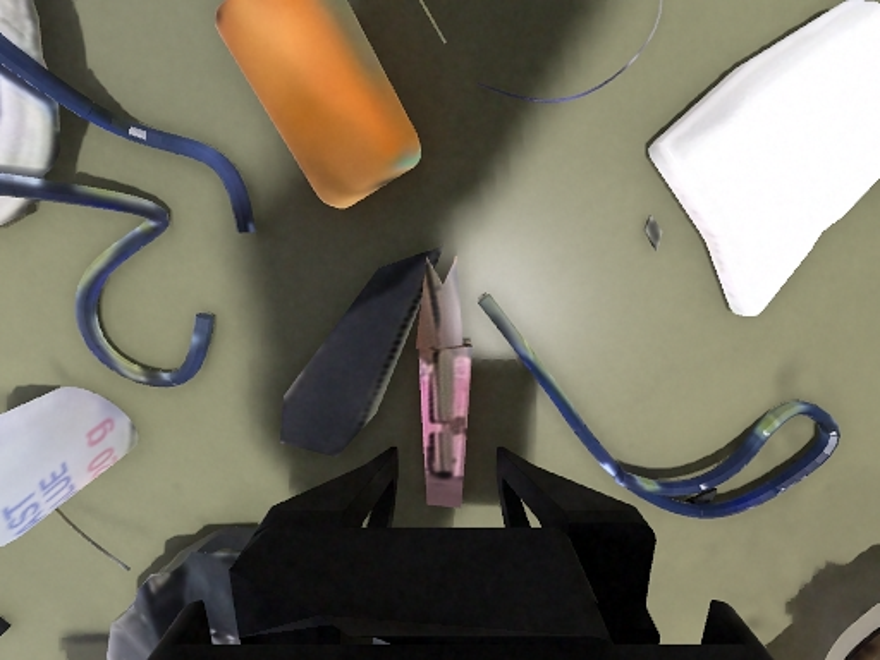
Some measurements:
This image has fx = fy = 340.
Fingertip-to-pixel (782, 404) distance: fifteen centimetres.
